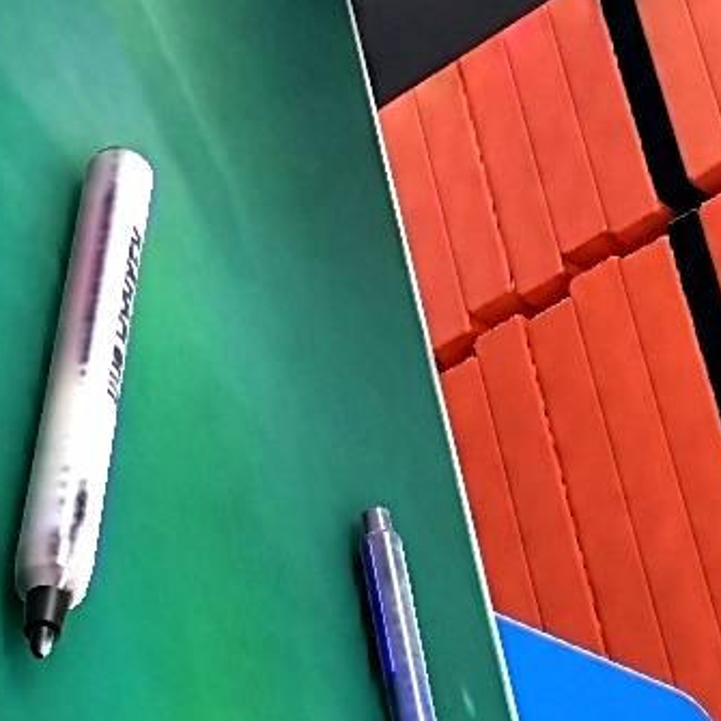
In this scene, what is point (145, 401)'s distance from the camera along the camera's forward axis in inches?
27.63

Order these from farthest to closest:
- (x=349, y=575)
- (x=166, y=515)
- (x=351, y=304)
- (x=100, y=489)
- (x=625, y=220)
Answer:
(x=625, y=220) > (x=351, y=304) > (x=349, y=575) > (x=166, y=515) > (x=100, y=489)

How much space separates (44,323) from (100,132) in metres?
0.08

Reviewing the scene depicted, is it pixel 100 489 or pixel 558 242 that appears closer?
pixel 100 489

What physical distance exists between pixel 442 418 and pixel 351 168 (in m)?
0.08

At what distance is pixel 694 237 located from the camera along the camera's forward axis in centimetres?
216.5

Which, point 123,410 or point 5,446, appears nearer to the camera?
point 5,446

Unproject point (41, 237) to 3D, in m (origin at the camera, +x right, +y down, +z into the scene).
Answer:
(-0.075, -0.029, 0.700)

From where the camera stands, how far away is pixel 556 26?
2313mm

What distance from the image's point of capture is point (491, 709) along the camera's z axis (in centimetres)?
76.3

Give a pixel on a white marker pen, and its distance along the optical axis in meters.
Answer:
[54, 562], 0.618 meters

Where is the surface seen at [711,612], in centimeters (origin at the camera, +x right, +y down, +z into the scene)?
(24.1, 17.3, 205.4)

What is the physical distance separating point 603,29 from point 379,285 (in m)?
1.49

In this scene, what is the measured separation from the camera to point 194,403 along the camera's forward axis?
2.358ft

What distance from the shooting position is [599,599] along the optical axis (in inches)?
83.37

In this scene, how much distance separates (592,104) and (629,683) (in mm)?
854

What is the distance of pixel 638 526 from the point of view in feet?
6.94

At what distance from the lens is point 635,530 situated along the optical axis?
6.941 ft
